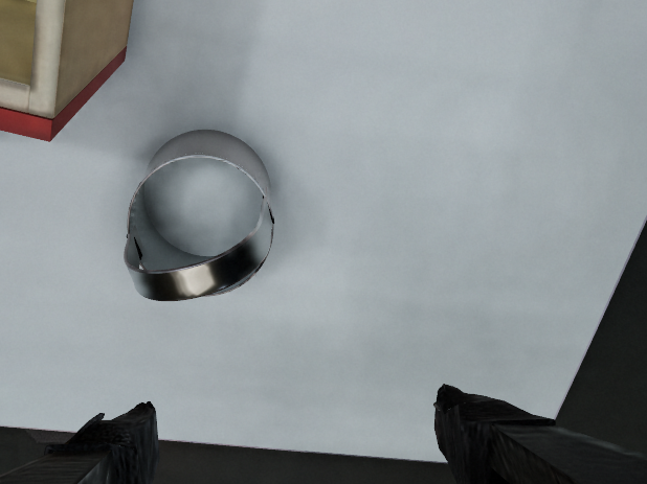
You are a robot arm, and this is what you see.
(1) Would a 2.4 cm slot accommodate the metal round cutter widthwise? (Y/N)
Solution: N
